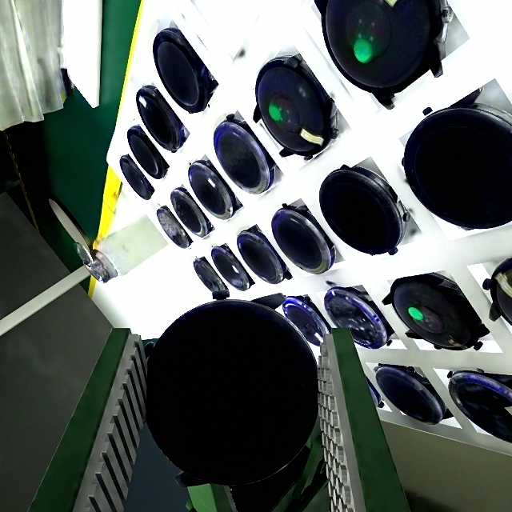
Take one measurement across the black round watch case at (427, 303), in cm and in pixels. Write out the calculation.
Actual span: about 5.0 cm
Opposite edges: (407, 276), (461, 350)
Span in the image = sqrt((461 - 407)^2 + (350 - 276)^2) = 92 px
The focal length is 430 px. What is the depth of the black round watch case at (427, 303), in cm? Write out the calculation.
Depth = focal length * actual span / span in the image = 430 * 5.0 / 92 = 23.4 cm
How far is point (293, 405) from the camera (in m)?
0.117
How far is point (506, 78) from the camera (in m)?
0.134
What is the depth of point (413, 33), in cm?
14.4
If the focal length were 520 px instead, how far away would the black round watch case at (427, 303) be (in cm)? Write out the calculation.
Depth = focal length * actual span / span in the image = 520 * 5.0 / 92 = 28.3 cm
